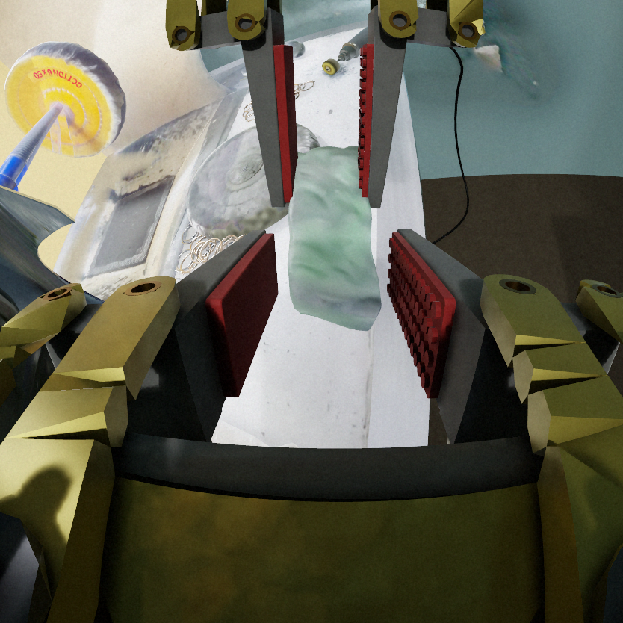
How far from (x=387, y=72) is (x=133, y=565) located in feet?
0.374

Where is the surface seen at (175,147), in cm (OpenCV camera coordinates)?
(-19.2, -23.3, 41.4)

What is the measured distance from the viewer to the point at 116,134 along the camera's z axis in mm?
278

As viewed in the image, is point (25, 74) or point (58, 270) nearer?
point (25, 74)

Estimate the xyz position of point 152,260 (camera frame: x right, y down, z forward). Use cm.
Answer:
(-16.5, -5.4, 32.0)

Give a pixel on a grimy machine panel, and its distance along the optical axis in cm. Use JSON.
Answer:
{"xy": [119, 181], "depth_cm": 46.3}

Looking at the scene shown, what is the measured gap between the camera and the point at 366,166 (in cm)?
10.4

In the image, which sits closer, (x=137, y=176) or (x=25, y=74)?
(x=25, y=74)

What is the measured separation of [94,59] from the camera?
7.80 inches

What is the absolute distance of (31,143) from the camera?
0.206 m

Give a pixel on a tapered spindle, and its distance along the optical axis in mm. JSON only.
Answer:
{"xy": [17, 167], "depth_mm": 196}

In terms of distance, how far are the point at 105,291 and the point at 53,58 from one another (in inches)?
10.35

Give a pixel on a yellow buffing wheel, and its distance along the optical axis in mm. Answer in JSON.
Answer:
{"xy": [79, 124], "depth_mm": 261}

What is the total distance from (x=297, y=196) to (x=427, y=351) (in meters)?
0.077

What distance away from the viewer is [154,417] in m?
0.051

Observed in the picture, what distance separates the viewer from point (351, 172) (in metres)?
0.117

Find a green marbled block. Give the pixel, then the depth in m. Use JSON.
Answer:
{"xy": [331, 232], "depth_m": 0.109}

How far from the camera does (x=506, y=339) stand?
0.033 metres

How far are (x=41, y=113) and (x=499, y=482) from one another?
0.437m

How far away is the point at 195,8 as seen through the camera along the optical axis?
0.065 m

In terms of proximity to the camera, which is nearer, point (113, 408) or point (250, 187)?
point (113, 408)
